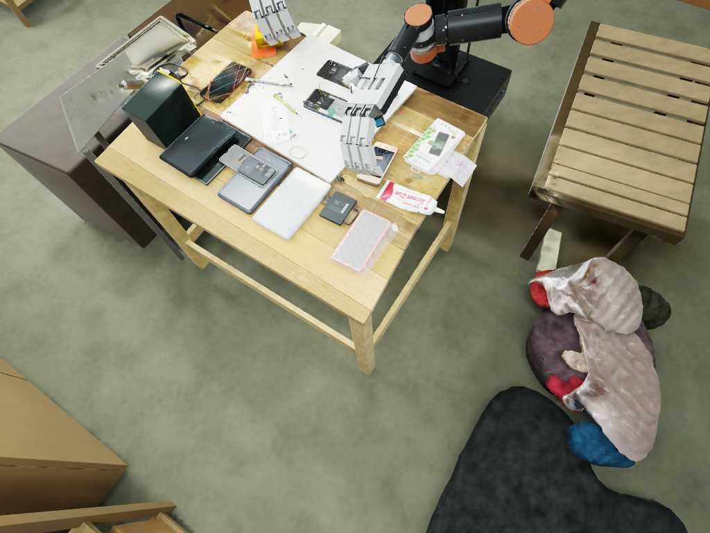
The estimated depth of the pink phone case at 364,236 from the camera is 3.7ft.
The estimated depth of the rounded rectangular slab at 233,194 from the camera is 4.0ft.
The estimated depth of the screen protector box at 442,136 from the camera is 4.1ft.
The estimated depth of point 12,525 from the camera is 2.9ft.
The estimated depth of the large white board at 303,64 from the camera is 4.6ft.
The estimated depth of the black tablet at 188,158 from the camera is 4.1ft.
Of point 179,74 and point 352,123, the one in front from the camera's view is point 352,123.
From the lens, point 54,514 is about 3.3ft away.
